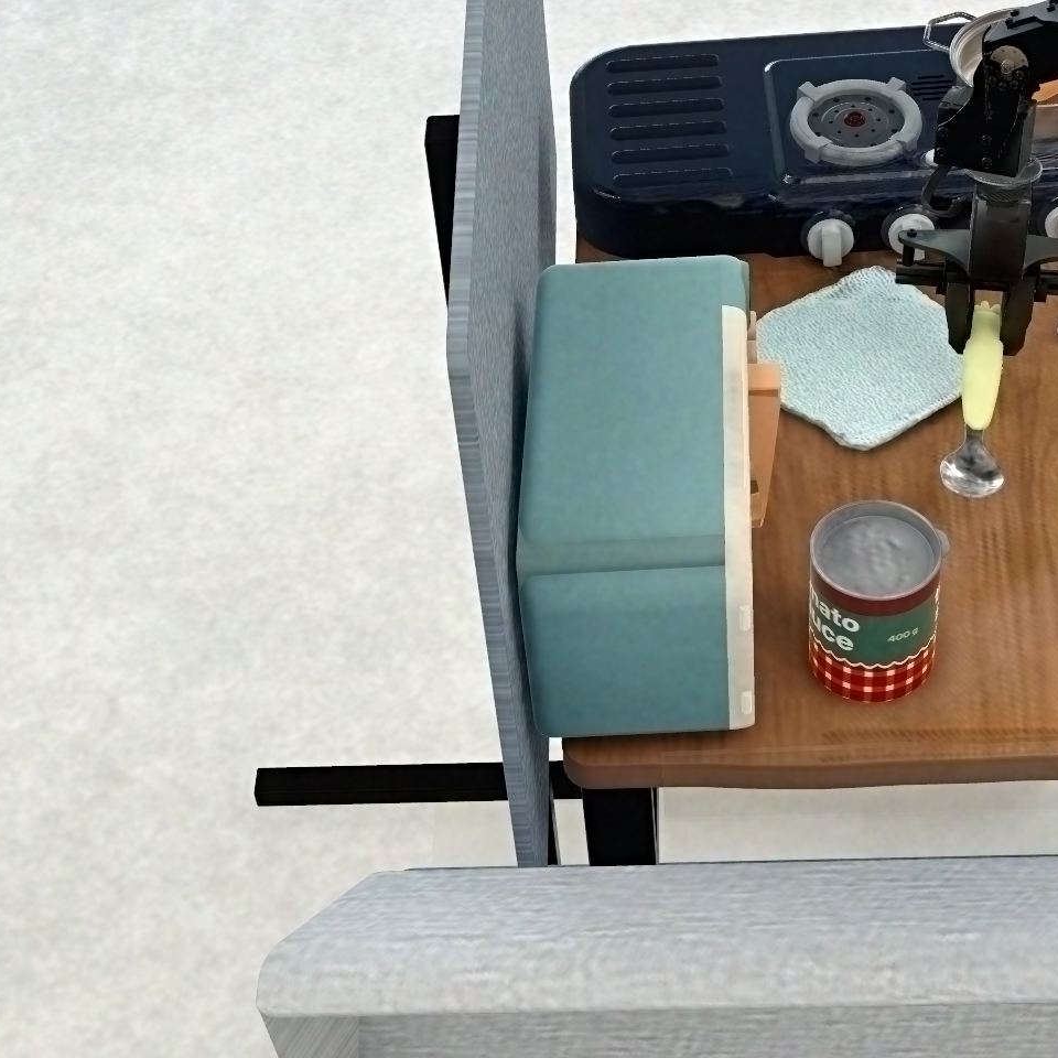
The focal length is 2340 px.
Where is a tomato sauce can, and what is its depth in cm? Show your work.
Pixel: (884, 544)
Edge pixels: (879, 500), (879, 702)
Apparent span = 702 − 500 = 202 px
True span ≈ 10.3 cm
Distance = focal length × true span / apparent span = 2340 × 10.3 / 202 = 119.3 cm
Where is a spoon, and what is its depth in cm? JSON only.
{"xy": [980, 479], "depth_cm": 123.4}
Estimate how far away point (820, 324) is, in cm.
137.6
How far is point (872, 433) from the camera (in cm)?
131.1
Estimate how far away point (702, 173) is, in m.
1.418
